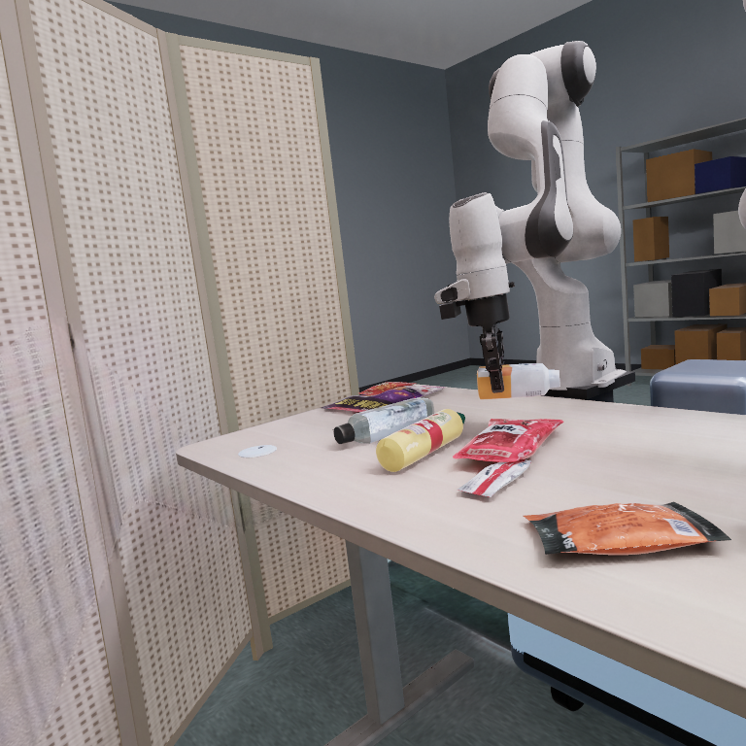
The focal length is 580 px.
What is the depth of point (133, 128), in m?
1.34
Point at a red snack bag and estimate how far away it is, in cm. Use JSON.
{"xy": [525, 437], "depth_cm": 91.2}
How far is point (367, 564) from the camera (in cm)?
130.7
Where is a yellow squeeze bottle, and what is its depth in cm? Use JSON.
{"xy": [406, 453], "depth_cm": 91.0}
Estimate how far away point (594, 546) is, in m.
0.58
